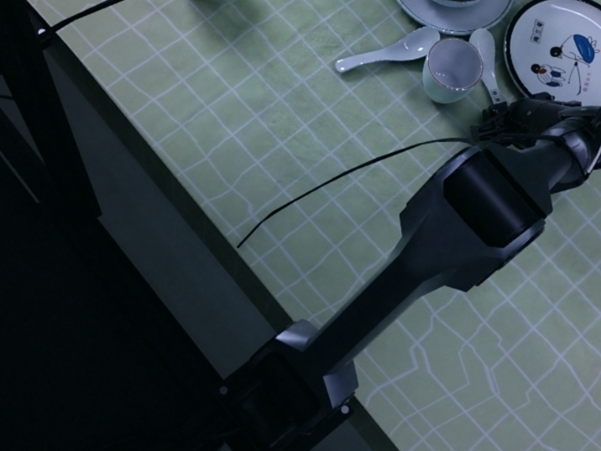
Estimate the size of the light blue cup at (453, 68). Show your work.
Physical span ~ 8.1 cm
Opposite edges: (453, 36), (453, 102)
Apparent span = 102 - 36 = 66 px
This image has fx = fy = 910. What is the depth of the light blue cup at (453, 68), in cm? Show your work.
Depth = focal length * physical span / apparent span = 910 * 8.1 / 66 = 111.7 cm
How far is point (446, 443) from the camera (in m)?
1.056
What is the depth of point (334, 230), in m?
1.107
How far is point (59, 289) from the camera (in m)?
1.069
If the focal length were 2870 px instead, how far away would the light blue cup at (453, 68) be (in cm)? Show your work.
Depth = focal length * physical span / apparent span = 2870 * 8.1 / 66 = 352.2 cm
